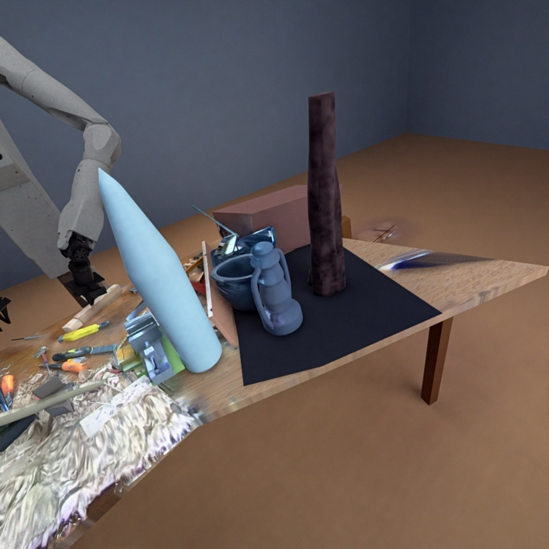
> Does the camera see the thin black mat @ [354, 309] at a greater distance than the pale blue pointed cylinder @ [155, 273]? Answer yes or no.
Yes
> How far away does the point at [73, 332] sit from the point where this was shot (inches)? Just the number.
41.7
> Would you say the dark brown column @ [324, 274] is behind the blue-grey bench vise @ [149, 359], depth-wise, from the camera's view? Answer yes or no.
Yes
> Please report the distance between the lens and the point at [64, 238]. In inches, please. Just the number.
35.3
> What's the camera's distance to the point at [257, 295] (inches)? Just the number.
28.9
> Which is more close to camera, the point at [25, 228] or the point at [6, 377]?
point at [6, 377]
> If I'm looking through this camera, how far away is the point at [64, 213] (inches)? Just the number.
37.1
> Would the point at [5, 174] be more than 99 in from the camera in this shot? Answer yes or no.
No
